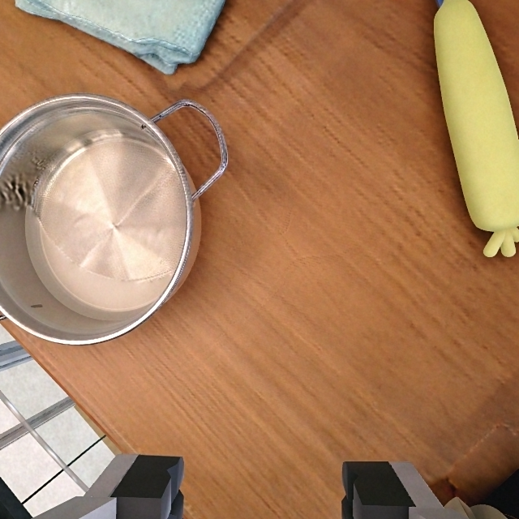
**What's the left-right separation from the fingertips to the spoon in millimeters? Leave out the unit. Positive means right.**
81

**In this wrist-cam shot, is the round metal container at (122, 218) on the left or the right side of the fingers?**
left

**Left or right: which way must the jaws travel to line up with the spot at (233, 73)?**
left

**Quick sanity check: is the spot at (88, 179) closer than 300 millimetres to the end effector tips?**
Yep.

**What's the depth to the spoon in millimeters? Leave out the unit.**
129

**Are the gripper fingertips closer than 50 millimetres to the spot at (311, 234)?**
Nope.

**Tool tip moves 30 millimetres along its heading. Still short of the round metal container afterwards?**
Yep.

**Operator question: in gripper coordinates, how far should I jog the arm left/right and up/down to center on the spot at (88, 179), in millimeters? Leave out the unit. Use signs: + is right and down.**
(-86, -92)

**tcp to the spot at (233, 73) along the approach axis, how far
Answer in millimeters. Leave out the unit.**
76

